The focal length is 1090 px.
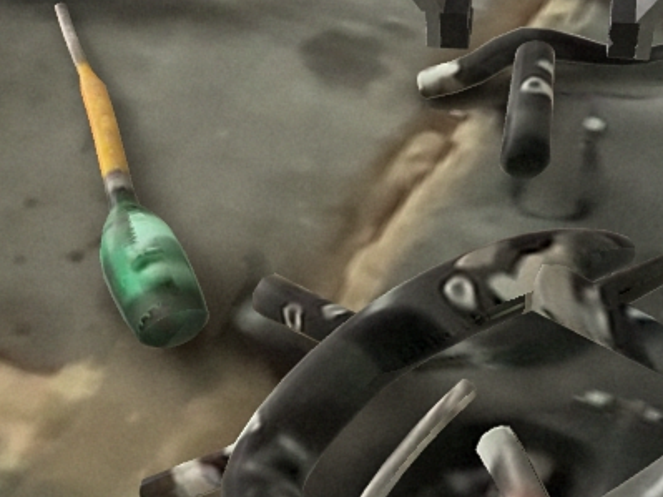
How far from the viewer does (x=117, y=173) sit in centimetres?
42.7

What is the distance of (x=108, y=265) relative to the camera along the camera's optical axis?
38.8cm

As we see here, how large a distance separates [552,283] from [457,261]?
0.096ft

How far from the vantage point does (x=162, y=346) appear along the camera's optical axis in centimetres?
37.6

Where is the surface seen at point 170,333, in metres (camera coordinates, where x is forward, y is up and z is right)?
(0.372, -0.029, -0.054)

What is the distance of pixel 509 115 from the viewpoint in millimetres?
406

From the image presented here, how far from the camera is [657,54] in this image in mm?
442

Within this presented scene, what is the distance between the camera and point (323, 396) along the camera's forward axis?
12.99 inches

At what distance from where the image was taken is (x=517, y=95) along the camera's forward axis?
1.340 feet

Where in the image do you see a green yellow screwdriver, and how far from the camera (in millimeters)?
(147, 241), 388 millimeters

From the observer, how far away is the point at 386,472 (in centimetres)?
30.1

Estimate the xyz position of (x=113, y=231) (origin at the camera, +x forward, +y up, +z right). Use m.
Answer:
(0.396, 0.006, -0.077)
